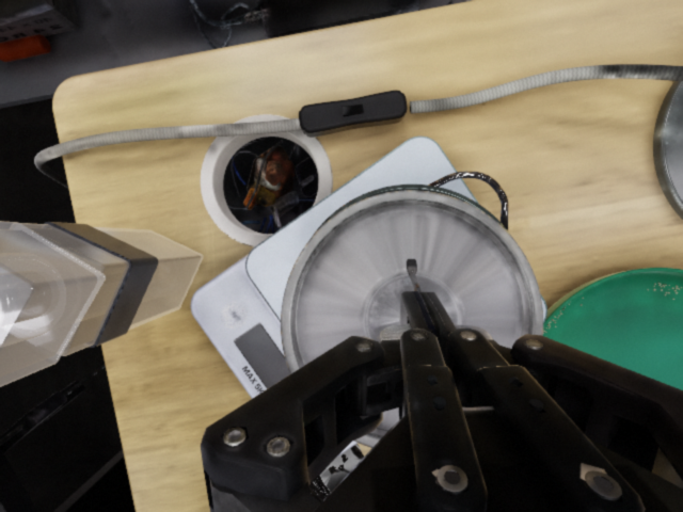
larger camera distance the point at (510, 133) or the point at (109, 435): The point at (109, 435).
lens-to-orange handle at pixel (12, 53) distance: 97 cm.
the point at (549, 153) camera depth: 27 cm.
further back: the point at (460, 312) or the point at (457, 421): The point at (460, 312).
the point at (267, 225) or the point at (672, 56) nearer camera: The point at (672, 56).
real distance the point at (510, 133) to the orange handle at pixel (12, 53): 126 cm.
